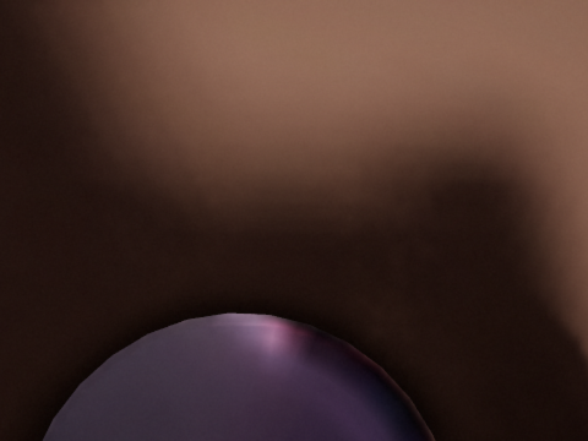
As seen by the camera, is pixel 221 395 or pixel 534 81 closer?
pixel 221 395

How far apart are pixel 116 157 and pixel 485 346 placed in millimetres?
60

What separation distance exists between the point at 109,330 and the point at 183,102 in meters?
0.035

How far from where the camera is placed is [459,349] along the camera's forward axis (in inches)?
4.75

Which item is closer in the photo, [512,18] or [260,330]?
[260,330]

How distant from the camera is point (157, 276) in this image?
12.4 centimetres

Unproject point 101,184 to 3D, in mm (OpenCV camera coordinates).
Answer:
(-28, -5, 127)

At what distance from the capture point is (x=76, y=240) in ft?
0.411

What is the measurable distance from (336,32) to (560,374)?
60 mm

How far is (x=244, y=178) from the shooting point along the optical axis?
0.126 m

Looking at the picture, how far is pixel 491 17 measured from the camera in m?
0.130

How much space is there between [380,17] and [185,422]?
0.067 metres

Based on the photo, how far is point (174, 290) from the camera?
0.405 ft

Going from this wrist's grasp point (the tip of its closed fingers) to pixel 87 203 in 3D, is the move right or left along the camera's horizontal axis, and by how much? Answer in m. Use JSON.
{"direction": "left", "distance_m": 0.032}

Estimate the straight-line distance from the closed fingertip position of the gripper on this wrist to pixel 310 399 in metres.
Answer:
0.011

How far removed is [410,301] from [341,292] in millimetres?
10

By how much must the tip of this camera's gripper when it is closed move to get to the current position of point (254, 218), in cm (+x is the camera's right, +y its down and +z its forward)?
(-0.7, -3.2, 1.4)

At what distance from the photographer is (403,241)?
0.406ft

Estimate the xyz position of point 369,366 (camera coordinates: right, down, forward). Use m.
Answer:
(0.010, 0.019, 0.109)

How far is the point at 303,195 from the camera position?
126 mm

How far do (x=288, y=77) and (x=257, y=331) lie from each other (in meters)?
0.041

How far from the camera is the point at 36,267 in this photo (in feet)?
0.409

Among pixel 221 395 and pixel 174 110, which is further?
pixel 174 110

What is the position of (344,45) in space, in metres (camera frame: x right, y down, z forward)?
(0.008, -0.027, 0.130)
